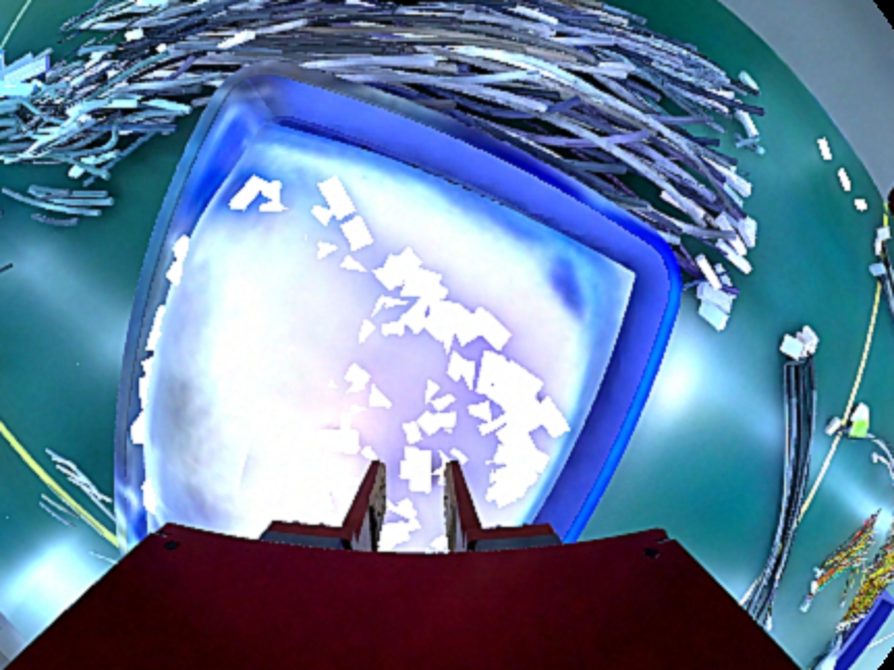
The gap from the gripper tips to the white connector housing at (326, 436) is around five centimetres.
The left-right offset of point (301, 432) with respect to the end effector is five centimetres left.
Relative to the gripper, point (610, 73) is on the right.
From the fingertips, the distance to point (314, 158) comes to seventeen centimetres.
By my estimate, point (301, 432) is seventeen centimetres from the camera.
In my own camera frame, to point at point (610, 73) I have to go up.
